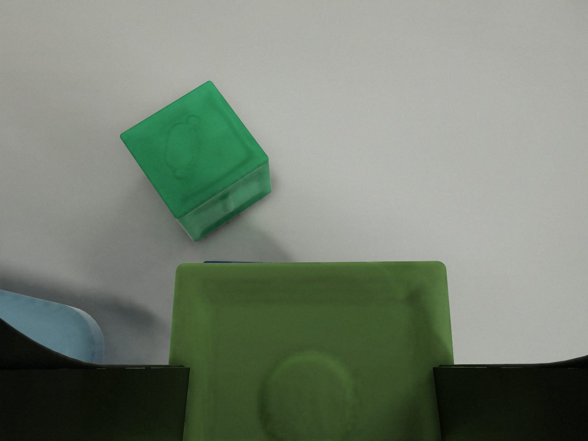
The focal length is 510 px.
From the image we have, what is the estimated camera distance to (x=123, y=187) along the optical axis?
0.302 metres

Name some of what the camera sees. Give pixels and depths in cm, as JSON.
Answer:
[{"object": "green block", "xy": [223, 179], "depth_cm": 24.9}]

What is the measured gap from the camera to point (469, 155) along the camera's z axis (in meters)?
0.312

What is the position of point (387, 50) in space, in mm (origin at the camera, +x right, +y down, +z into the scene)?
(60, -109, 330)

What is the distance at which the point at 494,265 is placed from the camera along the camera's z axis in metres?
0.294

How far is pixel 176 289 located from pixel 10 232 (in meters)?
0.238

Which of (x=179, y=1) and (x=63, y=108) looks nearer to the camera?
(x=63, y=108)

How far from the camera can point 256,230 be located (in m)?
0.297

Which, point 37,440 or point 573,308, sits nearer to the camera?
point 37,440

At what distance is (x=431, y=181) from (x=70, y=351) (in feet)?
0.708

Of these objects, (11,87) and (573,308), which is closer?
(573,308)

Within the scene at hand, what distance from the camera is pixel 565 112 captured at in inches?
12.64

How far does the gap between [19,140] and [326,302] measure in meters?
0.276

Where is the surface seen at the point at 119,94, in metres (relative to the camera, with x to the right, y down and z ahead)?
(-0.108, -0.078, 0.318)

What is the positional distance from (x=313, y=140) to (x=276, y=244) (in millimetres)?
69

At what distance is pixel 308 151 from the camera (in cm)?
31.0

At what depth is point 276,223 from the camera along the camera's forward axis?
0.298m

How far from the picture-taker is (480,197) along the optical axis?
30.5 centimetres
